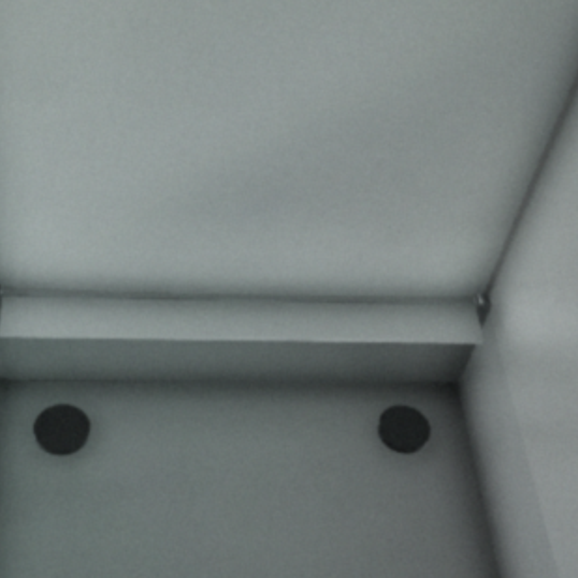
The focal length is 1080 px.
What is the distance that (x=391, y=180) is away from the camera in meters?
0.205

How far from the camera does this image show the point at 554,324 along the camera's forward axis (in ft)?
0.658

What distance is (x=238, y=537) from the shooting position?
222 millimetres

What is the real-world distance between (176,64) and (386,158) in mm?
44

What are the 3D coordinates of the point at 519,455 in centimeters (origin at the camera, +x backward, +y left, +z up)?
(-21.7, -4.7, -3.4)

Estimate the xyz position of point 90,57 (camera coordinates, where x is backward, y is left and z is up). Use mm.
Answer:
(-177, 32, 38)

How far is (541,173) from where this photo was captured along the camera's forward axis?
20.7cm

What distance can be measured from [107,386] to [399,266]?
0.071m

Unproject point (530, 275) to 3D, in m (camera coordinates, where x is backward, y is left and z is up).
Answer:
(-0.213, -0.048, 0.003)

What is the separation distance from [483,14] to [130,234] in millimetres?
79

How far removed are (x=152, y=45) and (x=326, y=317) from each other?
0.074 m

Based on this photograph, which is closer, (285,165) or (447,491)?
(285,165)

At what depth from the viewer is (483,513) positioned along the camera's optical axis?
0.766ft

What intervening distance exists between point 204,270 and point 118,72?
5.3 centimetres

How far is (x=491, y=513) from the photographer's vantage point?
232 millimetres

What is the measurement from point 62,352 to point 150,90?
7.4 cm

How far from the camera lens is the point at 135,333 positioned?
0.710 ft

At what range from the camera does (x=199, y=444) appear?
23.5 centimetres

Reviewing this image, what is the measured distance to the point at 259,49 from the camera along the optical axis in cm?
17.8

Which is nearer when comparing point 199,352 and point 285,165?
point 285,165
